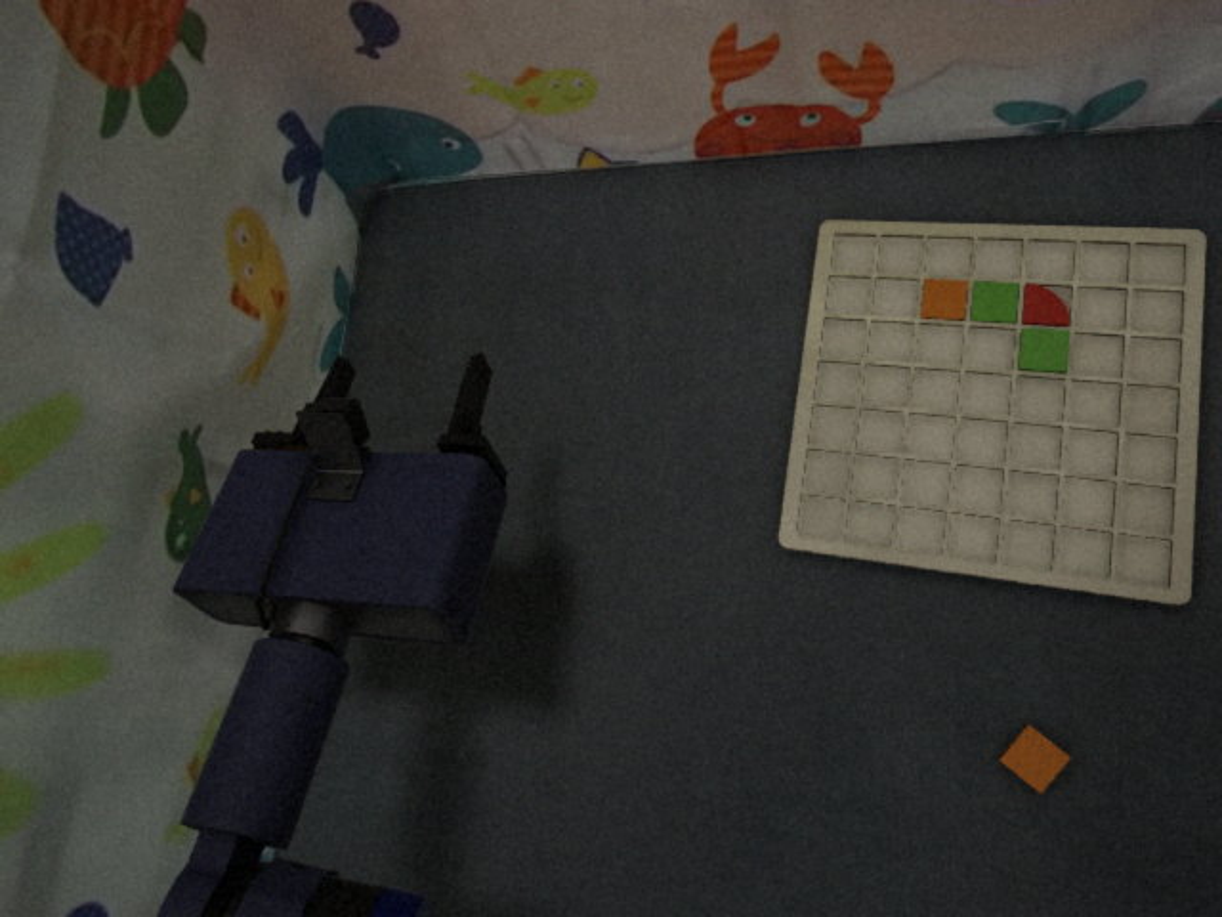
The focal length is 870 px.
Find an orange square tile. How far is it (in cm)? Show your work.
Pixel: (1022, 755)
Edge pixels: (1019, 776), (1048, 741)
Apparent span = sqrt((1048 - 1019)^2 + (776 - 741)^2) = 45 px
True span ≈ 2.5 cm
Distance from the camera = focal length * true span / apparent span = 870 * 2.5 / 45 = 48.3 cm
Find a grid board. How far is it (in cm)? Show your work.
Pixel: (1121, 434)
Edge pixels: (984, 578), (1000, 223)
Apparent span = sqrt((1000 - 984)^2 + (578 - 223)^2) = 355 px
True span ≈ 22.6 cm
Distance from the camera = focal length * true span / apparent span = 870 * 22.6 / 355 = 55.4 cm
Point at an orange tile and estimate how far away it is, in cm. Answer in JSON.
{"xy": [944, 298], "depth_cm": 55.1}
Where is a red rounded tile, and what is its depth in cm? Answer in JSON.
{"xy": [1037, 300], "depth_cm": 53.4}
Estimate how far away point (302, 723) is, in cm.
38.5
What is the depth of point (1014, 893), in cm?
47.6
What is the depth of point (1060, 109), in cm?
54.5
